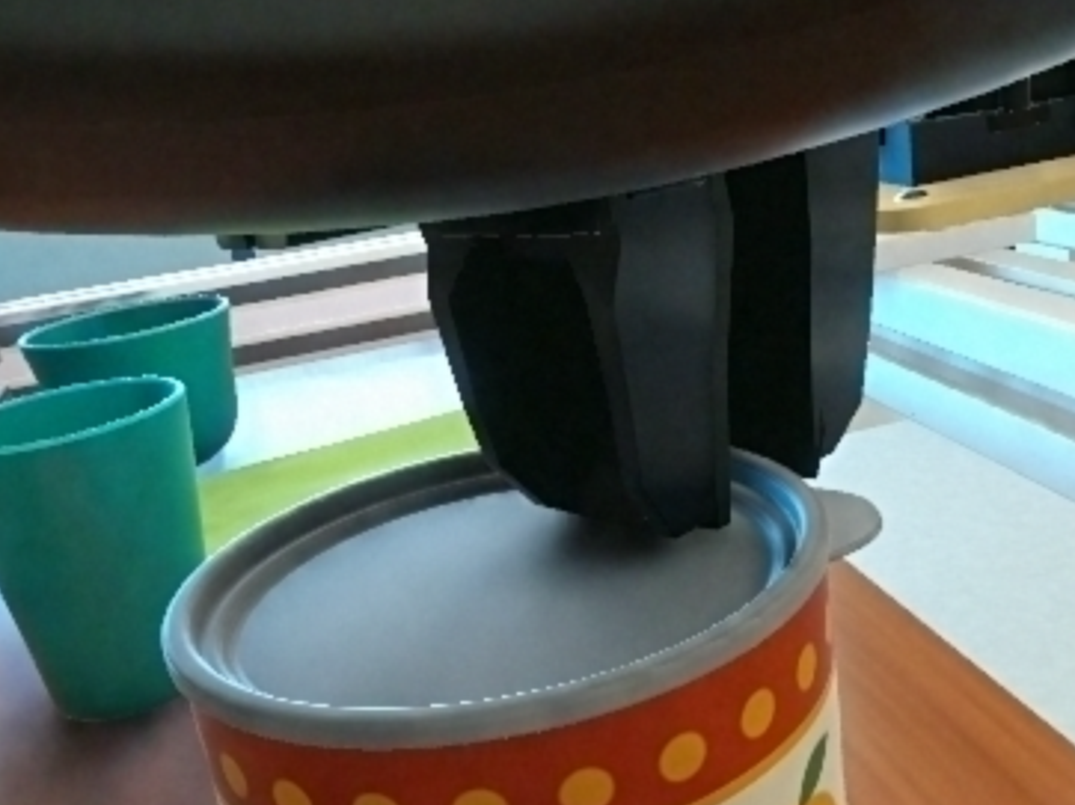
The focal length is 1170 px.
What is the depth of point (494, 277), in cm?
11.9
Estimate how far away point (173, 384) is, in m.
0.212
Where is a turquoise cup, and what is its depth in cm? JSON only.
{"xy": [69, 491], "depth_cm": 18.8}
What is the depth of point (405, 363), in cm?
43.7
